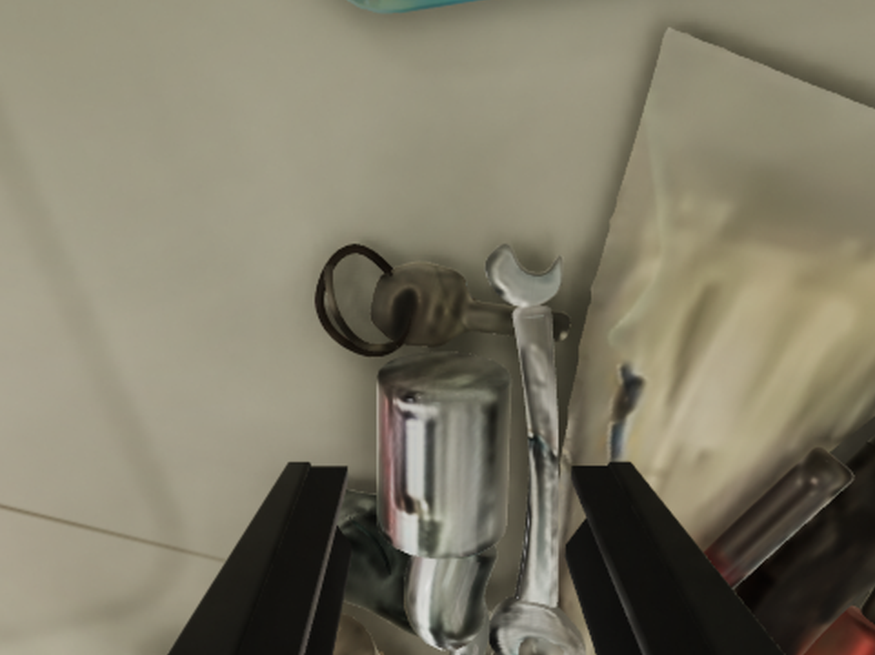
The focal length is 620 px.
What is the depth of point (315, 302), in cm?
15.2
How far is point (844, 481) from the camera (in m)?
0.148
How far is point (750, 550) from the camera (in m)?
0.155
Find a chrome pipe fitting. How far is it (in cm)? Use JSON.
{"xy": [459, 393], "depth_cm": 13.1}
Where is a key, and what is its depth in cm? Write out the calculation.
Pixel: (408, 299)
Opposite edges: (407, 345), (428, 262)
Size in pixels = √((428 − 407)² + (345 − 262)²) = 86 px
Physical size ≈ 2.1 cm
Distance from the camera = focal length × physical size ÷ size in pixels = 620 × 2.1 ÷ 86 = 15.1 cm
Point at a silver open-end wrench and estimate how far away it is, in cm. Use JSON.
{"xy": [541, 530], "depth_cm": 16.6}
